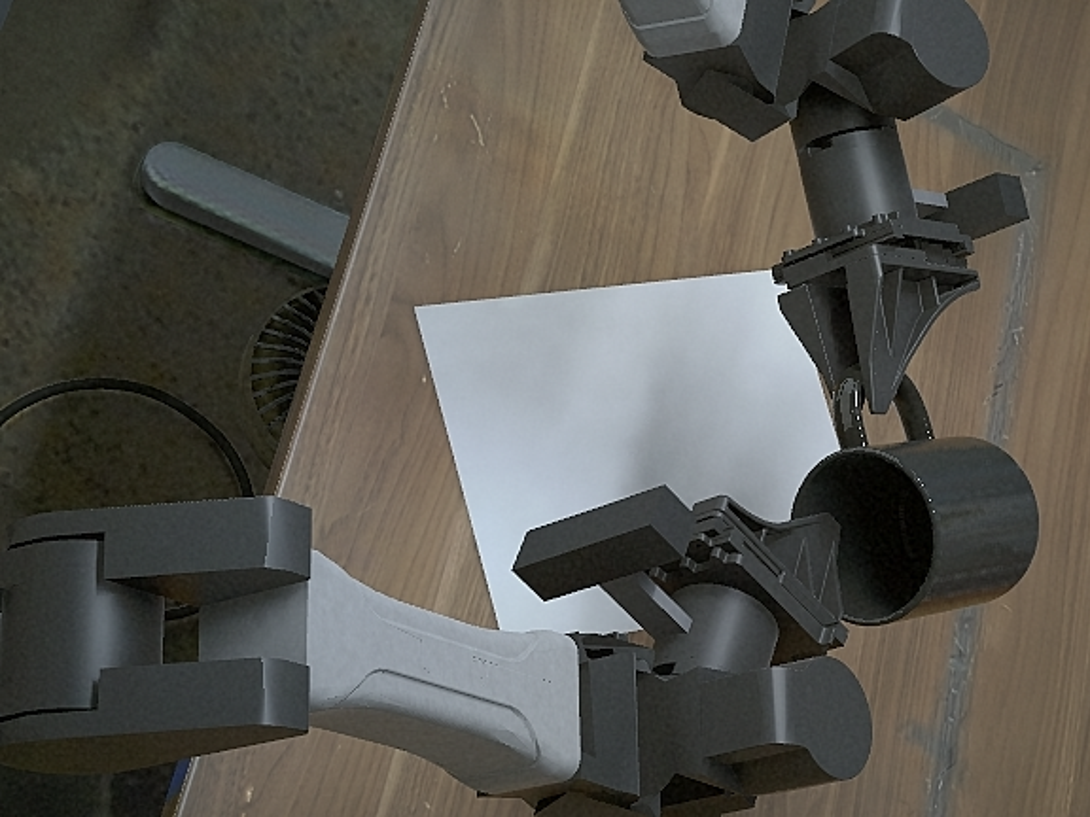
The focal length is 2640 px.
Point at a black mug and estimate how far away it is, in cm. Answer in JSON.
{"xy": [937, 521], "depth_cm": 131.4}
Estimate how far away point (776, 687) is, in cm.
117.4
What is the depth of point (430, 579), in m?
1.52
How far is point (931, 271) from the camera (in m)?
1.41
